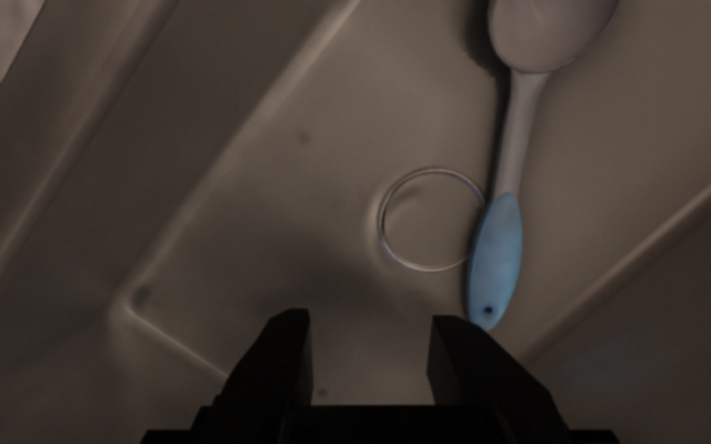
1. What's the distance to the point at (507,272) from the camera position? Use inches. Reply in plain English.
The point at (507,272) is at a depth of 5.3 in.
2. Are my finger tips less than 1 in off from the point at (483,245)?
No
3. Along the gripper's pointing direction, how far is the fingertip plane from the point at (497,48)? Use inches. Reply in plain English.
Only counting the approach direction, the point at (497,48) is forward of the fingertip plane by 0.7 in.
4. For the fingers to point straight at the point at (507,272), how much horizontal and vertical travel is needed? Use inches. Reply in plain English.
The horizontal and vertical correction to target the point at (507,272) is 1.9 in to the right and 0.5 in up.
